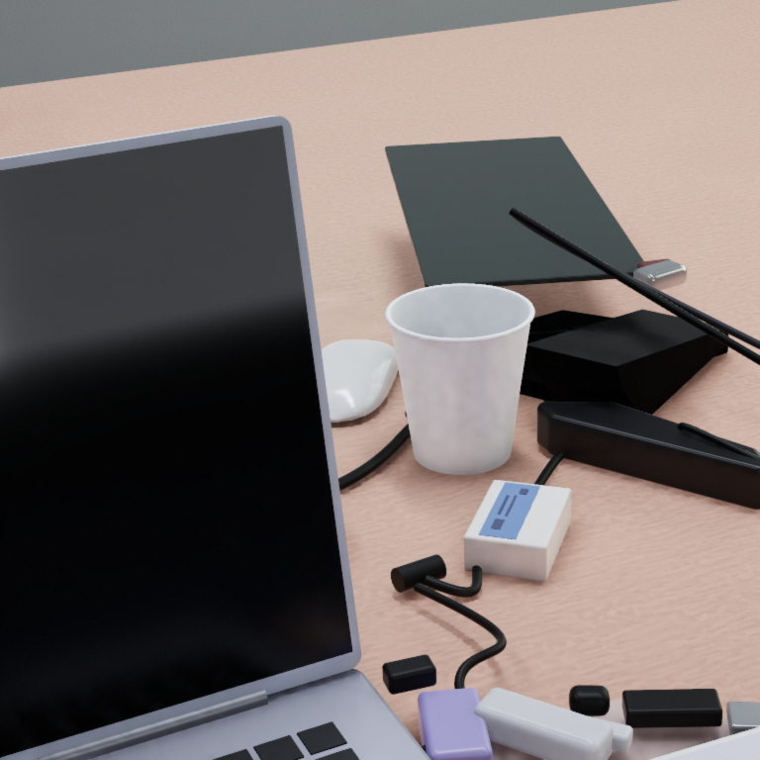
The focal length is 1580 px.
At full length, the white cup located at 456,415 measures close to 11 centimetres.
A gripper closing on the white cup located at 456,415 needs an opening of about 7 centimetres.
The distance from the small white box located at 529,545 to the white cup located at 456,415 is 11 centimetres.
